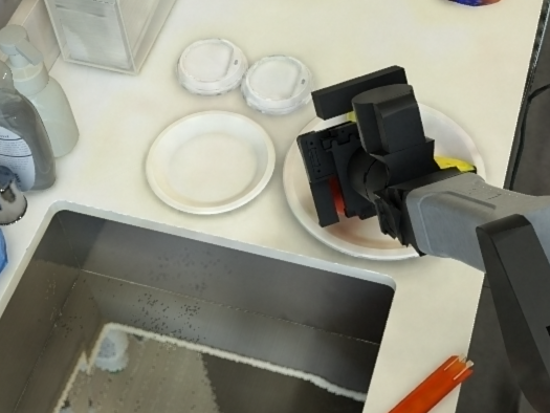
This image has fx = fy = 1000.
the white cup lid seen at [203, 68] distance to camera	125 centimetres
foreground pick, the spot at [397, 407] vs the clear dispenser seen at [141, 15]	the spot at [397, 407]
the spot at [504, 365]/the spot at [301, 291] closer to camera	the spot at [301, 291]
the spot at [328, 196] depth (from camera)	104 centimetres
